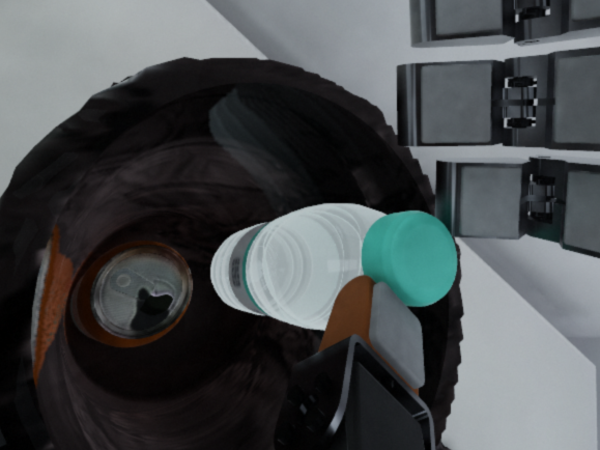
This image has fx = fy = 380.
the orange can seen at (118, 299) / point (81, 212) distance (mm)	105
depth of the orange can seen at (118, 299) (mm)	257
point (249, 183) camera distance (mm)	290
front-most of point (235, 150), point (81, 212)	point (81, 212)
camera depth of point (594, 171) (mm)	110
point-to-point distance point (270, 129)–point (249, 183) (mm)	81
